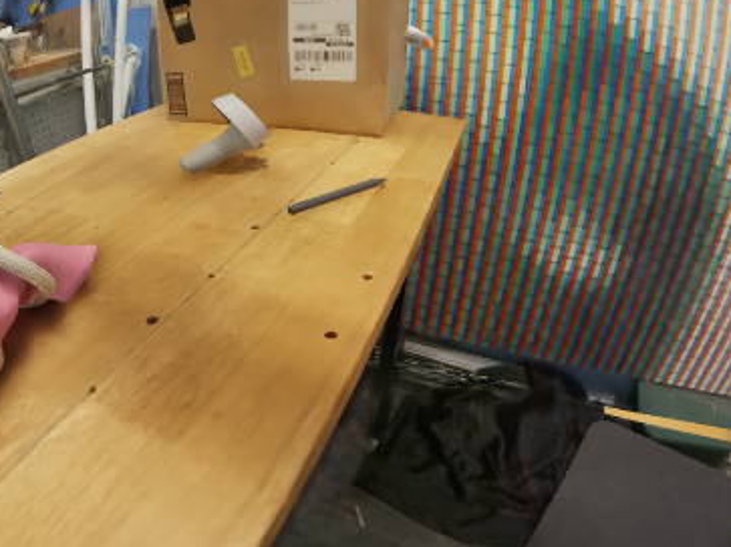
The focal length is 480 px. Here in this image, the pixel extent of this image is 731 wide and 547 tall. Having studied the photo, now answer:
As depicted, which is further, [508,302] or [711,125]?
[508,302]

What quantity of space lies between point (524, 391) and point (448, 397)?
249mm

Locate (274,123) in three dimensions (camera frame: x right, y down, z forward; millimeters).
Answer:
(-144, -241, 735)

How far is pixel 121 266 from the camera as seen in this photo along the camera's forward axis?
1.256 ft

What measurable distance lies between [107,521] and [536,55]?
1.112 metres

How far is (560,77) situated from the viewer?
3.182 feet

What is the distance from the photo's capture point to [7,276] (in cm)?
27.2

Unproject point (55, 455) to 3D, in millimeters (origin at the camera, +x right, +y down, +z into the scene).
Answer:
(-170, 108, 218)

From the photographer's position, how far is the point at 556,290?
1.219 meters

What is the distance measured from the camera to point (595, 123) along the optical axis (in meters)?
0.994

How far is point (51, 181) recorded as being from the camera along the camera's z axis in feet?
1.739

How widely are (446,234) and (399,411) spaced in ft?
1.737

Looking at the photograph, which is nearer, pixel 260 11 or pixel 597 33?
pixel 260 11

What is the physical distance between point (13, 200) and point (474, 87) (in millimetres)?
964

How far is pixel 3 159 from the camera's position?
1023 mm

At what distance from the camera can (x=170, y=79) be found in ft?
2.373

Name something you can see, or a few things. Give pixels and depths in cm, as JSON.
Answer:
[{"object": "pen", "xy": [365, 186], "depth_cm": 53.6}, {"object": "controller", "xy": [252, 131], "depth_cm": 53.2}]

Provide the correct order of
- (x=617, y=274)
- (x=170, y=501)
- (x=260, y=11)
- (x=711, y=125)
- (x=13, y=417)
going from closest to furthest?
(x=170, y=501)
(x=13, y=417)
(x=260, y=11)
(x=711, y=125)
(x=617, y=274)
